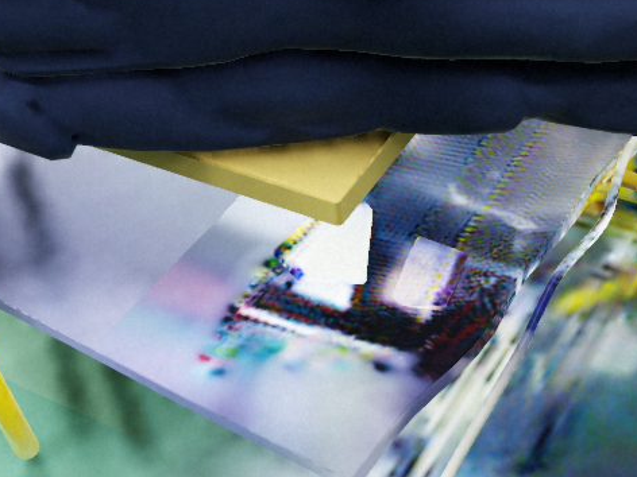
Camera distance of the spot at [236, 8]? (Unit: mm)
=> 555 mm.
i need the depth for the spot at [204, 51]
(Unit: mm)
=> 577 mm.
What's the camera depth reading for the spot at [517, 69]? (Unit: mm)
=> 572 mm.
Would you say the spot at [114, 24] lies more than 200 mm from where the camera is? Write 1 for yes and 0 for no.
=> 1
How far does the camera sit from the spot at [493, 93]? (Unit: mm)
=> 573 mm.
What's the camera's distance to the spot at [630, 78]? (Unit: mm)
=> 557 mm.
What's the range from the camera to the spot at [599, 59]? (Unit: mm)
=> 537 mm.
